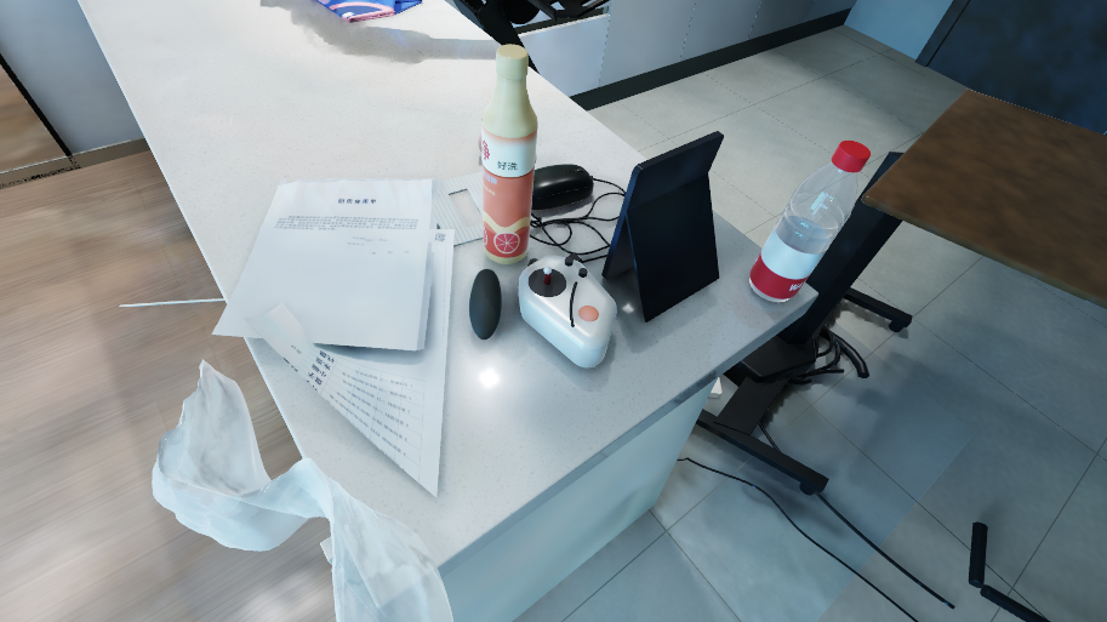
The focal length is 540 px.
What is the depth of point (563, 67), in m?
2.17
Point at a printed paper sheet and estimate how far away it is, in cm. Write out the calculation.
Pixel: (401, 404)
Edge pixels: (276, 352), (446, 363)
Apparent span = √((446 − 276)² + (363 − 352)²) = 170 px
Physical span ≈ 15.6 cm
Distance from the camera = focal length × physical span / apparent span = 540 × 15.6 / 170 = 49.6 cm
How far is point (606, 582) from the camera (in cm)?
121.3
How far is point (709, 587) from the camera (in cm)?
122.9
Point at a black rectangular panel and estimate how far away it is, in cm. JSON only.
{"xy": [672, 216], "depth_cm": 59.9}
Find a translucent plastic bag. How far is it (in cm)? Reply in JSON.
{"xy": [240, 500], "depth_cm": 37.5}
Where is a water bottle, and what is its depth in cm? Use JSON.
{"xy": [805, 228], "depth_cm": 56.5}
